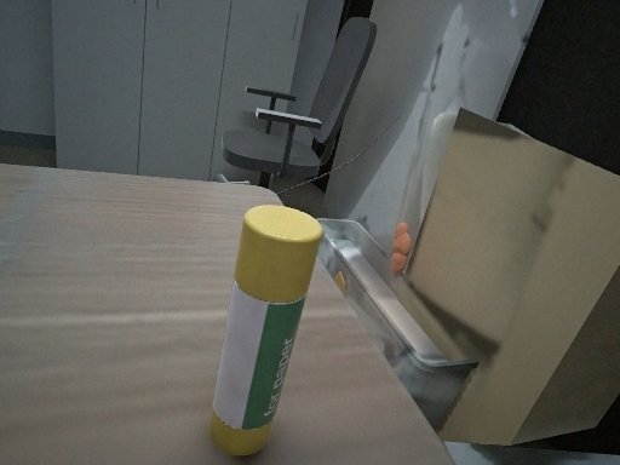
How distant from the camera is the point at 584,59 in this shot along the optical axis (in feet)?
4.310

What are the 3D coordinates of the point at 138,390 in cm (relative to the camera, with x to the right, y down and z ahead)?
(-7.7, 7.1, 19.1)

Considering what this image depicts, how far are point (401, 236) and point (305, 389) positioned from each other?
1212mm

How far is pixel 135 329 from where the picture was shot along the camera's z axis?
224 millimetres

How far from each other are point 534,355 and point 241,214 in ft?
2.695

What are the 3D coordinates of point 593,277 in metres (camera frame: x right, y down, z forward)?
(0.542, 0.087, 0.813)

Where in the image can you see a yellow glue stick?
(251, 375)

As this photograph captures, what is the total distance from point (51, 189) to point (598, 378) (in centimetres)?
112.4

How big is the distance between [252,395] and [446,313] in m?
1.113

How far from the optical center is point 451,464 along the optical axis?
0.192m

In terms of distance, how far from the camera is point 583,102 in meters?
1.301

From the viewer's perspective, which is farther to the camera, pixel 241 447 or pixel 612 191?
pixel 612 191

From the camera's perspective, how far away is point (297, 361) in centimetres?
23.0

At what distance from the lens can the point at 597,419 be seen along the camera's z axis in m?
1.073

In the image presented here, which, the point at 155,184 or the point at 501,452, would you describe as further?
the point at 501,452

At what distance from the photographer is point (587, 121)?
128.2cm

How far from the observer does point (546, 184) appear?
914 millimetres

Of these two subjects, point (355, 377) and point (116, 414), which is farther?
point (355, 377)
